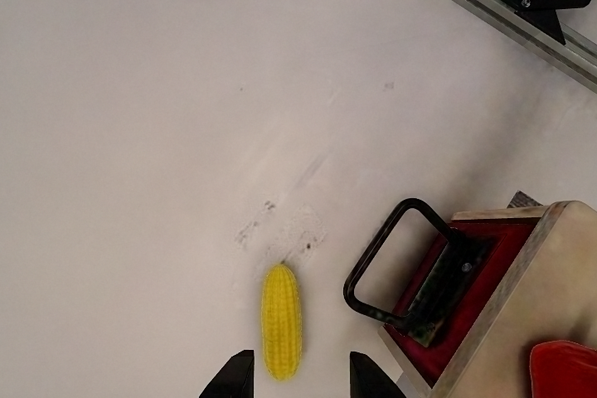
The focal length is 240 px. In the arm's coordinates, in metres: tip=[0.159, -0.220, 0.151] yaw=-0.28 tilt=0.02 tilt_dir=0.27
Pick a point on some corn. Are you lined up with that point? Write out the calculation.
Corn: pixel (279, 319)
Where the gripper would land: (300, 318)
Offset right in the picture ≈ -0.017 m
Offset up in the picture ≈ 0.005 m
Picture right, in the arm's axes = (cos(yaw), sin(yaw)) = (cos(-0.28), sin(-0.28)) = (0.961, -0.276)
Picture up, in the arm's axes = (-sin(yaw), cos(yaw)) = (0.276, 0.961)
Move = offset right × picture right + offset up × picture up = -0.017 × (0.961, -0.276) + 0.005 × (0.276, 0.961) = (-0.015, 0.009) m
Goal = tip + move = (0.159, -0.220) + (-0.015, 0.009) = (0.144, -0.211) m
Distance to move = √((-0.015)² + 0.009²) = 0.017 m
Lined up (within 0.02 m)? 0.017 < 0.02, so yes
